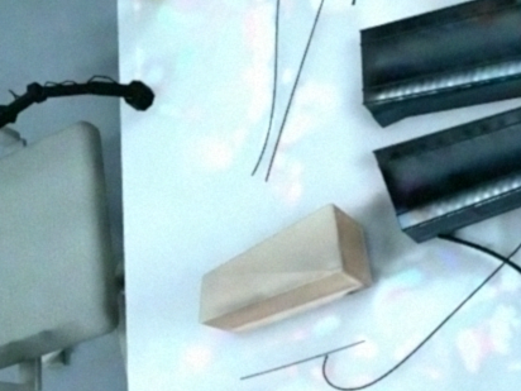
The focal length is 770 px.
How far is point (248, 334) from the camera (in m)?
1.019
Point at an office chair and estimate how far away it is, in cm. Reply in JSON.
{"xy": [0, 263], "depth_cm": 158.7}
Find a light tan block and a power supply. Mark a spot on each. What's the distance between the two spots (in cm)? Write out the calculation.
Light tan block: pixel (314, 246), depth ≈ 89.4 cm
Power supply: pixel (441, 195), depth ≈ 88.2 cm
Offset in the image plane ≈ 15.6 cm
Depth offset = 89.4 - 88.2 = 1.2 cm
Total distance = √(offset in the image plane² + depth offset²) = √(15.6² + 1.2²) = 15.6 cm
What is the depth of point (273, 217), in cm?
104.8
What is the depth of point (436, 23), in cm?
94.3
